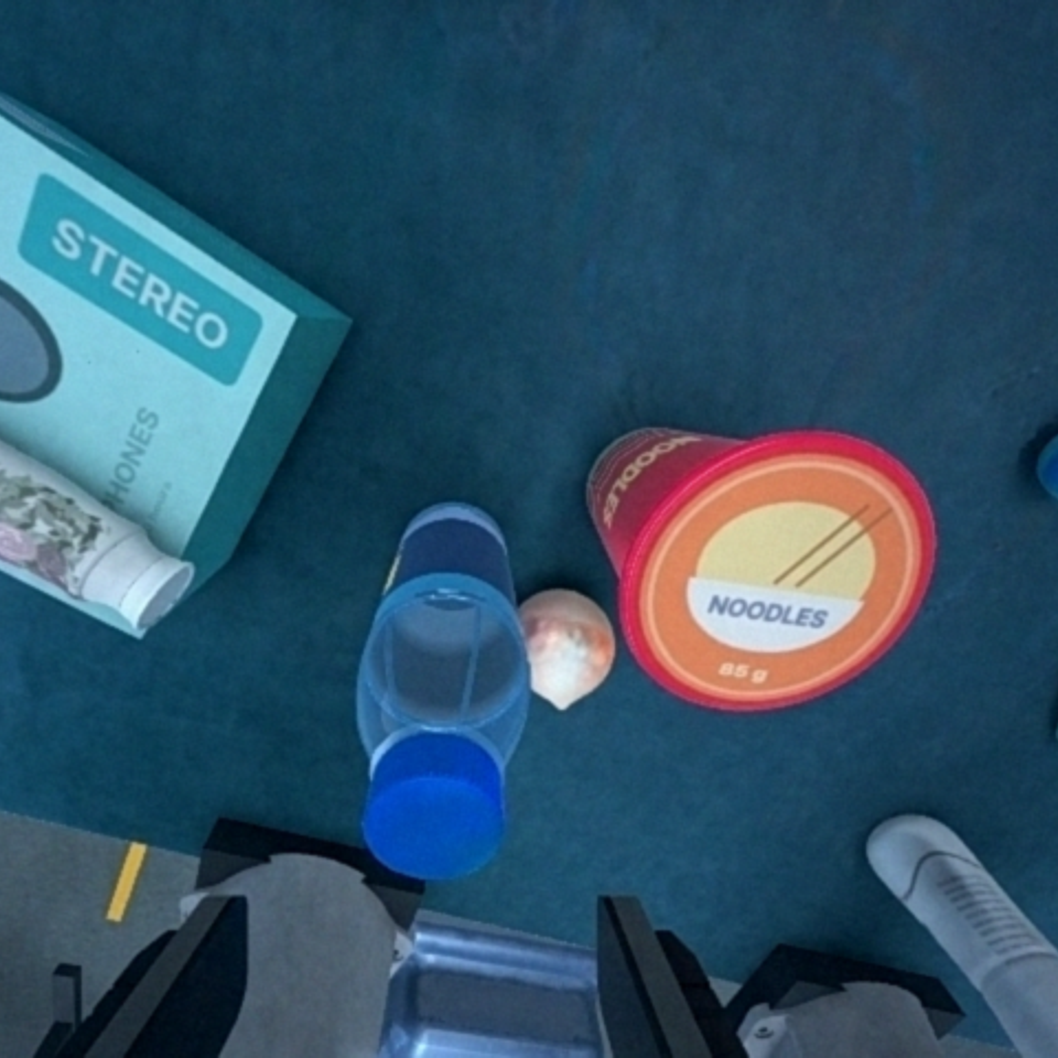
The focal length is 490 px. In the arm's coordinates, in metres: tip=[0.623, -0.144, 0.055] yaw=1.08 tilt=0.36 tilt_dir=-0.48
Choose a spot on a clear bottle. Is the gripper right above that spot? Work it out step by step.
Clear bottle: pixel (428, 660)
Where the gripper would land: (433, 800)
Gap right in the image ~ -0.003 m
Gap up in the image ~ 0.014 m
Image right, in the arm's axes = (cos(yaw), sin(yaw)) = (cos(1.08), sin(1.08)) = (0.471, 0.882)
Image up, in the arm's axes = (-sin(yaw), cos(yaw)) = (-0.882, 0.471)
Move = gap right * image right + gap up * image up = -0.003 * (0.471, 0.882) + 0.014 * (-0.882, 0.471) = (-0.014, 0.004) m
New position = tip + move = (0.623, -0.144) + (-0.014, 0.004) = (0.609, -0.140) m
Distance to move = sqrt((-0.014)**2 + 0.004**2) = 0.015 m
Lined up (within 0.02 m)? 0.015 < 0.02, so yes
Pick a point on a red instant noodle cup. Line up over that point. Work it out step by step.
Red instant noodle cup: pixel (732, 611)
Where the gripper would land: (433, 800)
Gap right in the image ~ 0.105 m
Gap up in the image ~ 0.016 m
Image right, in the arm's axes = (cos(yaw), sin(yaw)) = (cos(1.08), sin(1.08)) = (0.471, 0.882)
Image up, in the arm's axes = (-sin(yaw), cos(yaw)) = (-0.882, 0.471)
Move = gap right * image right + gap up * image up = 0.105 * (0.471, 0.882) + 0.016 * (-0.882, 0.471) = (0.035, 0.100) m
New position = tip + move = (0.623, -0.144) + (0.035, 0.100) = (0.658, -0.044) m
Distance to move = sqrt(0.035**2 + 0.100**2) = 0.106 m
Lined up already (within 0.02 m)? 0.106 >= 0.02, so no
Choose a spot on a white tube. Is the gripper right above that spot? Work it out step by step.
White tube: pixel (102, 567)
Where the gripper would land: (433, 800)
Gap right in the image ~ -0.123 m
Gap up in the image ~ 0.031 m
Image right, in the arm's axes = (cos(yaw), sin(yaw)) = (cos(1.08), sin(1.08)) = (0.471, 0.882)
Image up, in the arm's axes = (-sin(yaw), cos(yaw)) = (-0.882, 0.471)
Move = gap right * image right + gap up * image up = -0.123 * (0.471, 0.882) + 0.031 * (-0.882, 0.471) = (-0.085, -0.094) m
New position = tip + move = (0.623, -0.144) + (-0.085, -0.094) = (0.538, -0.238) m
Distance to move = sqrt((-0.085)**2 + (-0.094)**2) = 0.127 m
Lined up (within 0.02 m)? 0.127 >= 0.02, so no
